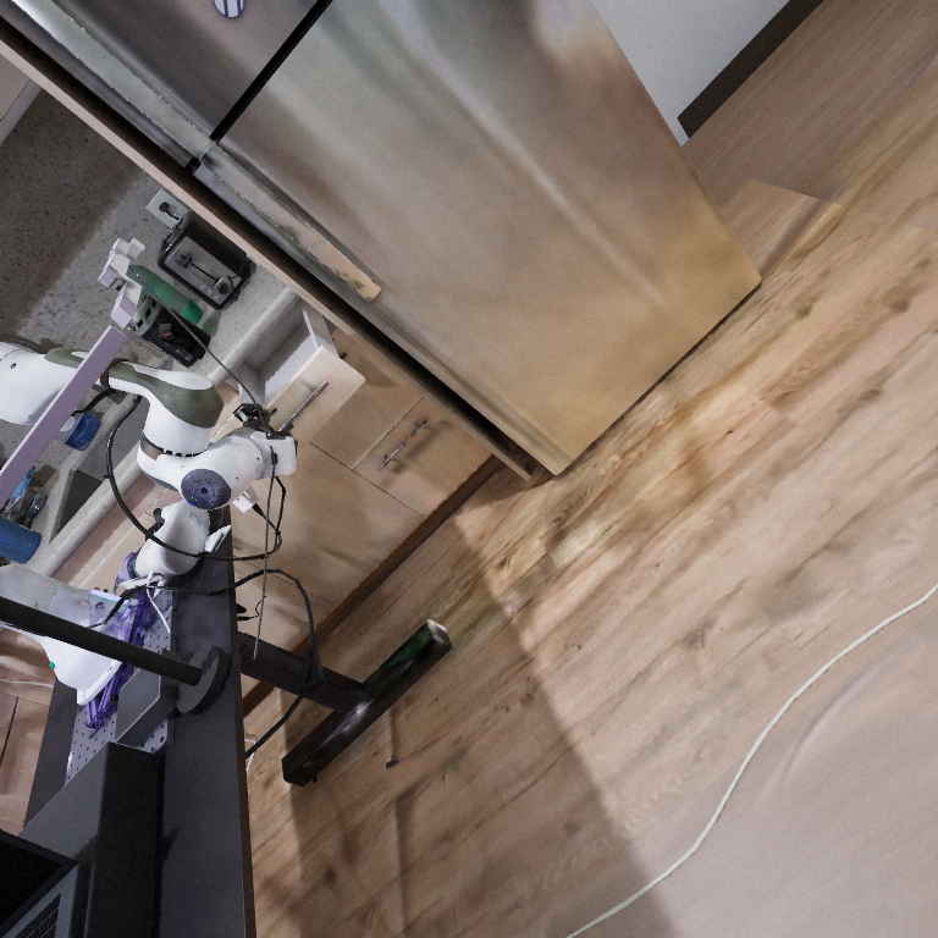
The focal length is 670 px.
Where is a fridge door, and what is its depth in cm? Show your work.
Pixel: (601, 271)
Opposite edges: (310, 20), (698, 341)
Size in the image = sqrt((698 - 310)^2 + (341 - 20)^2) = 504 px
True size: about 113.8 cm
Depth = focal length * true size / size in the image = 670 * 113.8 / 504 = 151.3 cm
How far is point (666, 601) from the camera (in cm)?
146.6
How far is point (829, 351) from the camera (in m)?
1.512
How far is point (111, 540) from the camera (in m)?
1.746
